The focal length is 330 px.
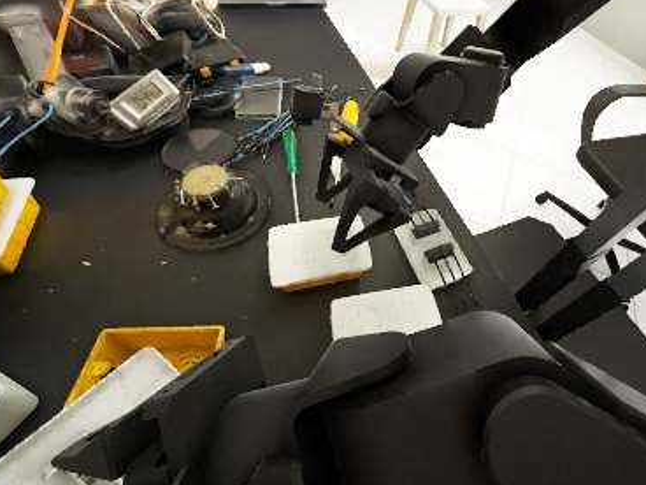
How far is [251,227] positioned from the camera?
0.503 m

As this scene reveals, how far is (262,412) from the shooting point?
0.186 meters

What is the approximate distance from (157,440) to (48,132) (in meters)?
0.608

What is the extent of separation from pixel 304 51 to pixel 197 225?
52.6cm

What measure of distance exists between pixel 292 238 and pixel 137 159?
316 mm

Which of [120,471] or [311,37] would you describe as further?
[311,37]

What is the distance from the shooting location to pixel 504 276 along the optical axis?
0.934 m

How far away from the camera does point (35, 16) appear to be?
613 millimetres

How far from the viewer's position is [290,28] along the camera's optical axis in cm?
80.8

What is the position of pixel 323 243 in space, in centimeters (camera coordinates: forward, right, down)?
(42.4, 1.5, -0.8)

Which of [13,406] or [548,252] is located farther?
[548,252]

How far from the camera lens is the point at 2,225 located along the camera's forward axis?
0.469 m

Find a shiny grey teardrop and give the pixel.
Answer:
(81, 108)

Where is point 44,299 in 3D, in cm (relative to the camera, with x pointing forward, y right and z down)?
(47.8, -28.7, 4.6)

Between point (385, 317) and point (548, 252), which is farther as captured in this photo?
point (548, 252)

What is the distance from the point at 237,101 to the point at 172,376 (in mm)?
499

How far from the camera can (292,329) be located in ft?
1.422

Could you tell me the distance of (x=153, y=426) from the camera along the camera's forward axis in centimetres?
20.4
